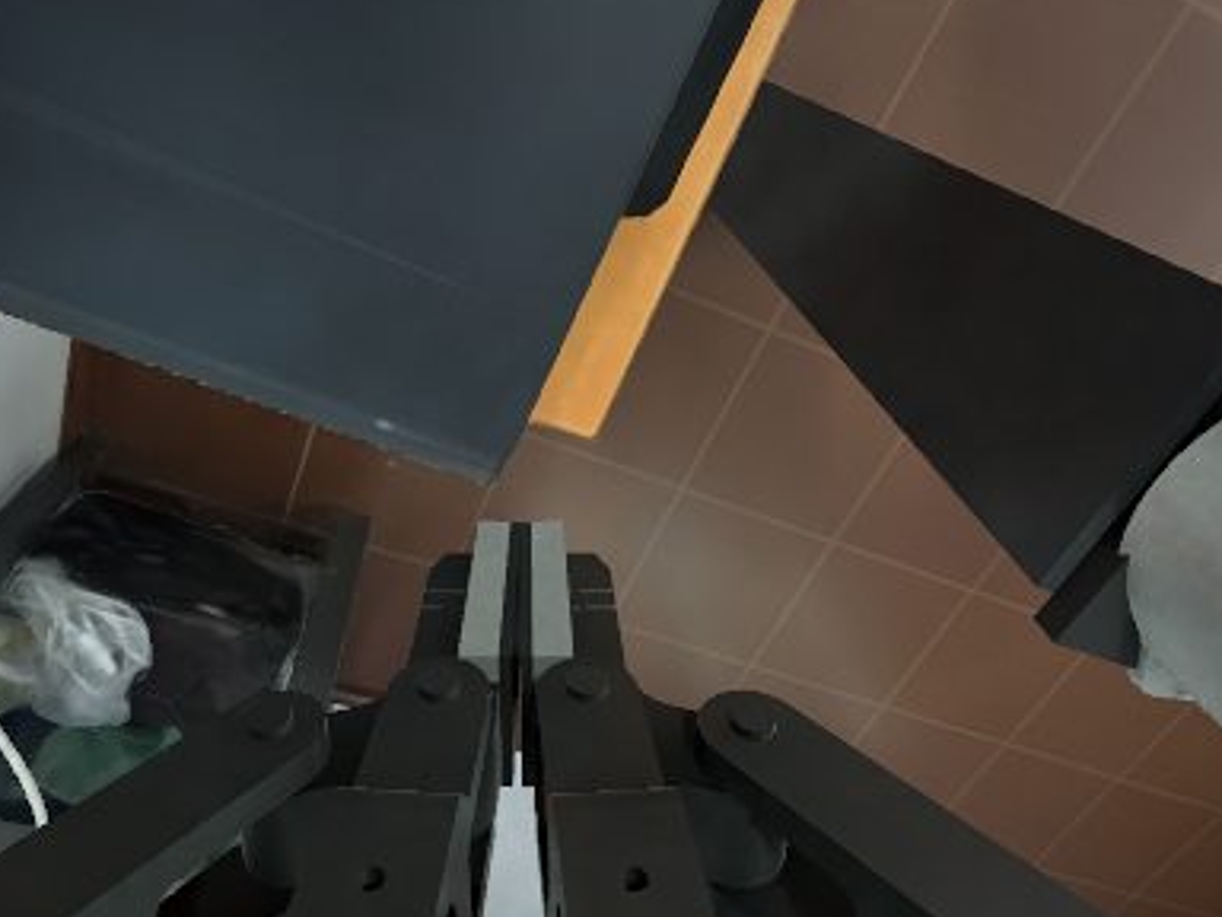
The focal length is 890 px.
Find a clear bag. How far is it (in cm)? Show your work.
Pixel: (112, 644)
Edges: (64, 564), (103, 725)
Apparent span = sqrt((103 - 64)**2 + (725 - 564)**2) = 166 px
Actual span ~ 18.9 cm
Distance = focal length * actual span / apparent span = 890 * 18.9 / 166 = 101.3 cm
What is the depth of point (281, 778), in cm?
9.3
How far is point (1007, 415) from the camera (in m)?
0.45
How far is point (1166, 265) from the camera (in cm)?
38.6
